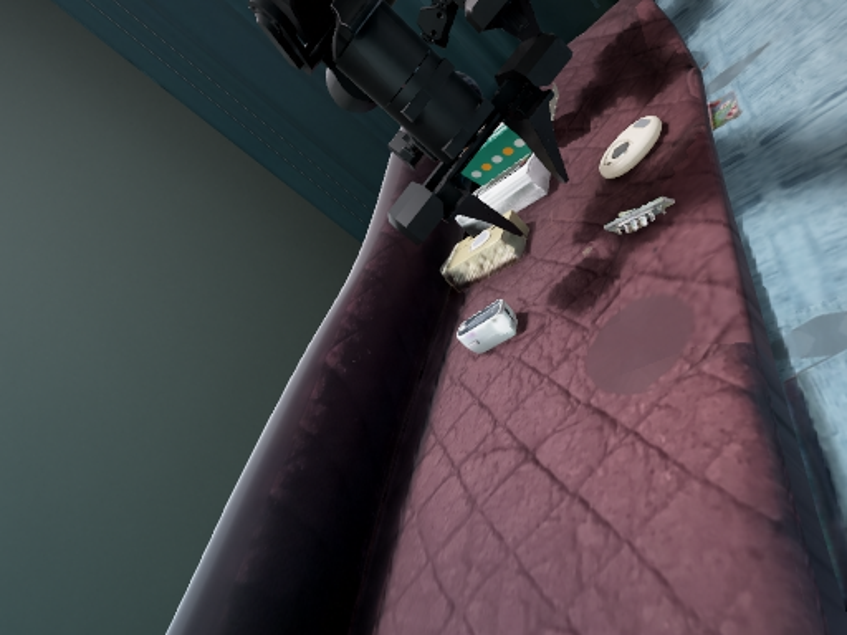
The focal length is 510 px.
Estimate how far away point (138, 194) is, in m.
1.553
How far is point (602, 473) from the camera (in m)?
0.308
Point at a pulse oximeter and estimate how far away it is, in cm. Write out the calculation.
Position in the image: (498, 319)
Edge pixels: (464, 343), (513, 312)
Apparent span = √((513 - 464)² + (343 - 312)²) = 58 px
Physical span ≈ 5.6 cm
Distance from the camera = focal length × physical span / apparent span = 510 × 5.6 / 58 = 49.2 cm
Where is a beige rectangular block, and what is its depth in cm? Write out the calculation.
Position in the image: (495, 253)
Edge pixels: (446, 280), (527, 227)
Apparent span = √((527 - 446)² + (280 - 227)²) = 97 px
Physical span ≈ 11.6 cm
Distance from the camera = focal length × physical span / apparent span = 510 × 11.6 / 97 = 61.0 cm
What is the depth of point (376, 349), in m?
0.525
